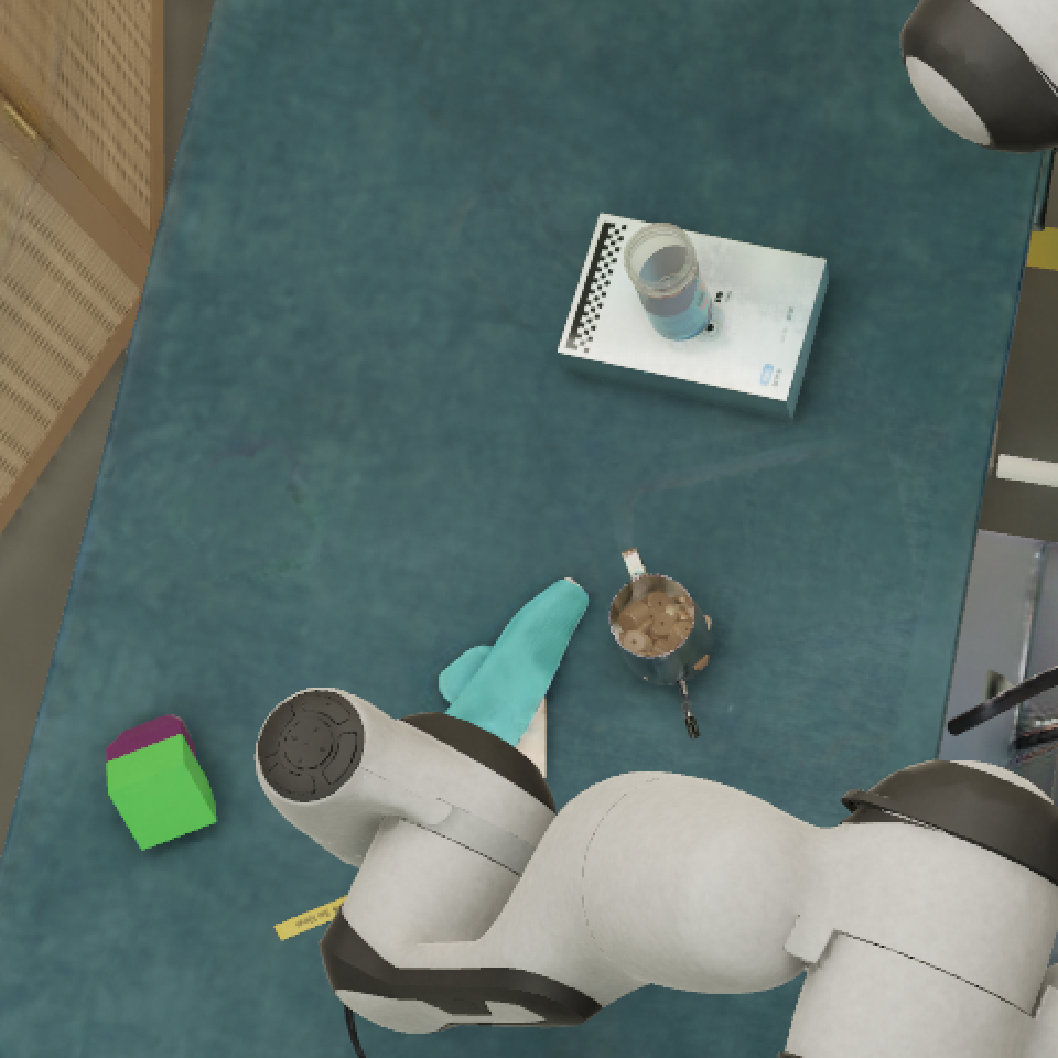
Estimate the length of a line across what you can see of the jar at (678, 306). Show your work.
Real size ≈ 5.1 cm
Endpoints: (648, 318), (709, 294)
Size in pixels = sqrt((709 - 648)^2 + (318 - 294)^2) = 66 px
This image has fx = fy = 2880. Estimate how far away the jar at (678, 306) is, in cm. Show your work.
Distance = focal length * real size / size in pixels = 2880 * 5.1 / 66 = 222.5 cm
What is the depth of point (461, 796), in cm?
170.9
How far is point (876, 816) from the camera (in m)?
1.433
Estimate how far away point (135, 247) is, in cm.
310.6
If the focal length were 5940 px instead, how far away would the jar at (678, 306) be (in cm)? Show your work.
Distance = focal length * real size / size in pixels = 5940 * 5.1 / 66 = 459.0 cm
